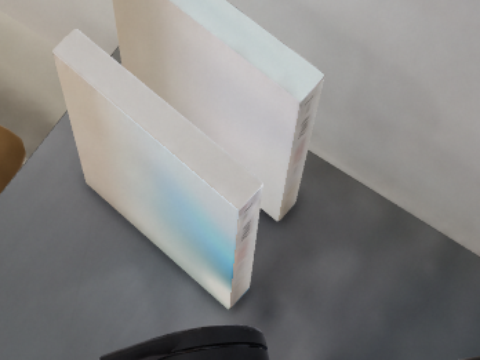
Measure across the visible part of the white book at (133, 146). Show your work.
Physical span ≈ 16.7 cm
Edges: (59, 80), (253, 253)
Span in pixels = √((253 − 59)² + (253 − 80)²) = 260 px
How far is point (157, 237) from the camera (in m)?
0.88
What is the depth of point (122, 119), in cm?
71.4
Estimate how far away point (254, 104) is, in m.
0.76
